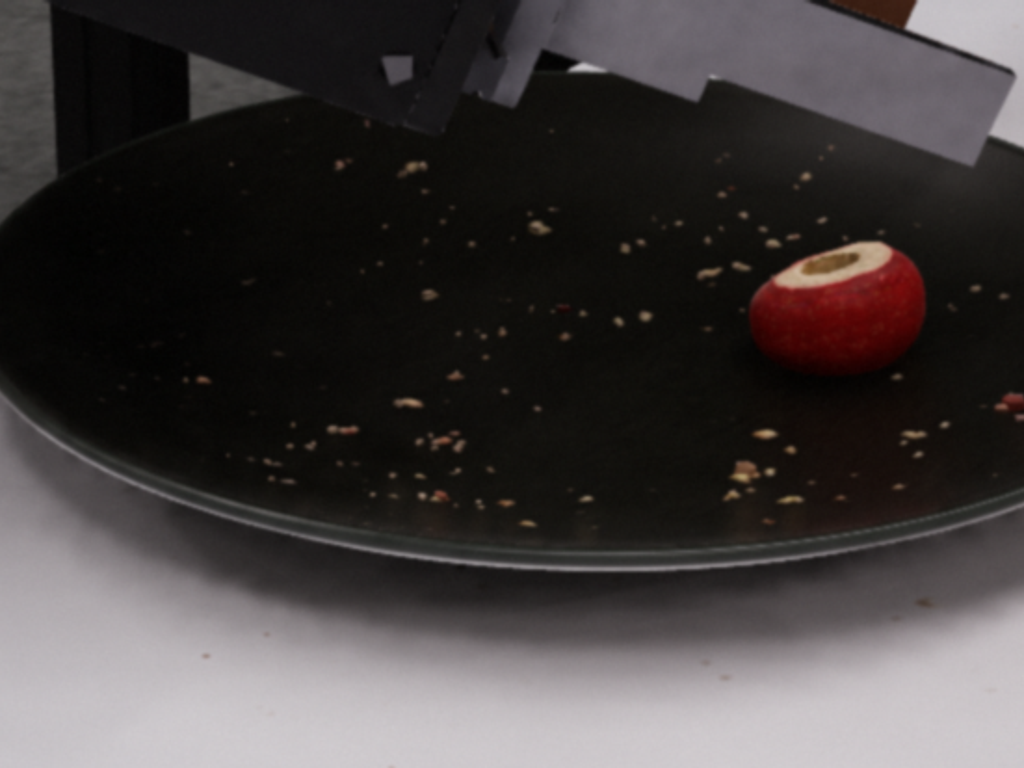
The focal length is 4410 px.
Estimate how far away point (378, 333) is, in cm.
76.5
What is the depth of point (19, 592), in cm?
69.9
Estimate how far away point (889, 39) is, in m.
0.693
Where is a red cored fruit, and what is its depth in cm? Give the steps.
Pixel: (840, 298)
Endpoints: (754, 339), (923, 289)
Size in the image = sqrt((923 - 754)^2 + (339 - 289)^2) = 176 px
Real size ≈ 2.9 cm
Depth = focal length * real size / size in the image = 4410 * 2.9 / 176 = 72.7 cm
